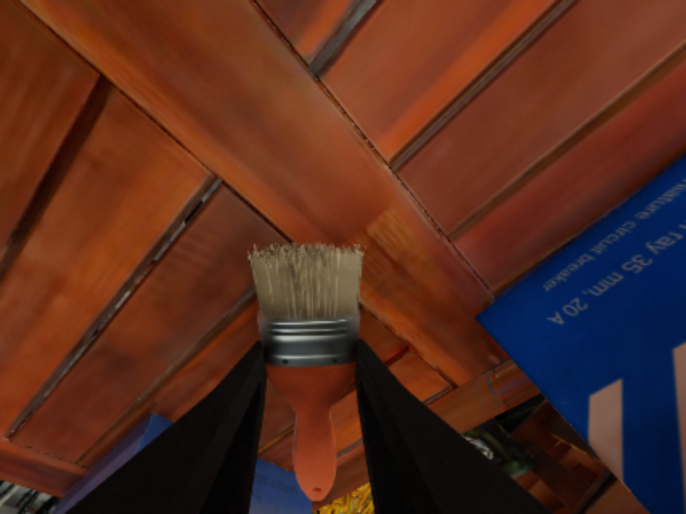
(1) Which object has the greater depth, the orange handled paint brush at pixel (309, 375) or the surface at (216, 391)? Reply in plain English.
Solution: Between the orange handled paint brush at pixel (309, 375) and the surface at (216, 391), the object deeper in the scene is the orange handled paint brush at pixel (309, 375).
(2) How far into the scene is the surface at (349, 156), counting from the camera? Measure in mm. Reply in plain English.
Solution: The surface at (349, 156) lies at roughly 102 mm from the camera.
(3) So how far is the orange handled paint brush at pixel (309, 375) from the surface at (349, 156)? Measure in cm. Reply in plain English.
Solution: The orange handled paint brush at pixel (309, 375) and the surface at (349, 156) are 8.4 cm apart.
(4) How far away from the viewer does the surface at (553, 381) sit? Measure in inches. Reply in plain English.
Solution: The estimated depth of the surface at (553, 381) from the camera is 4.3 in.
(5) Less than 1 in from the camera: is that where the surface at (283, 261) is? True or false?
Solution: False
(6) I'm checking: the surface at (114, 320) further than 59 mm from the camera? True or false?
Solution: True
